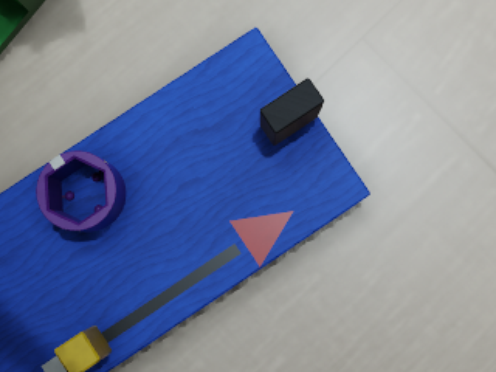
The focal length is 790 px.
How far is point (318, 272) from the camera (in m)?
0.43
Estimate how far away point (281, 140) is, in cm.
40.2
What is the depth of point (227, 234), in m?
0.40
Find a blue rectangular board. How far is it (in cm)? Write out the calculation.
Location: (86, 239)
Edges: (44, 164), (160, 336)
Size in the image = √((160 - 44)² + (336 - 164)²) = 207 px
True size ≈ 10.3 cm
Distance from the camera = focal length × true size / size in the image = 790 × 10.3 / 207 = 39.3 cm
